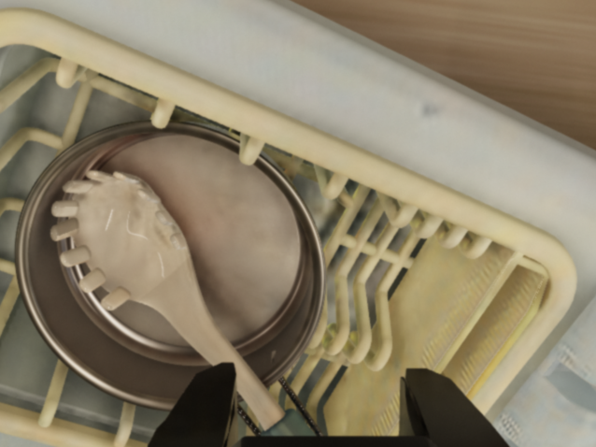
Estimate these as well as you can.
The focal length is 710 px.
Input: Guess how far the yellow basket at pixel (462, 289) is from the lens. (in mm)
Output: 224 mm from the camera.
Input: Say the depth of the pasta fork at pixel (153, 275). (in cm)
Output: 23.8 cm.
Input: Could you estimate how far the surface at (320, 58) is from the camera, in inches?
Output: Close to 7.2 in.
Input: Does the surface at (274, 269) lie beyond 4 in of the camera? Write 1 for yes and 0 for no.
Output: 1
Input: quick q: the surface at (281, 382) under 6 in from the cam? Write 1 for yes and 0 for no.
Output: 0
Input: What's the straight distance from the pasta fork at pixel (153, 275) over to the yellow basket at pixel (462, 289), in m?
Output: Best guess: 0.102 m.
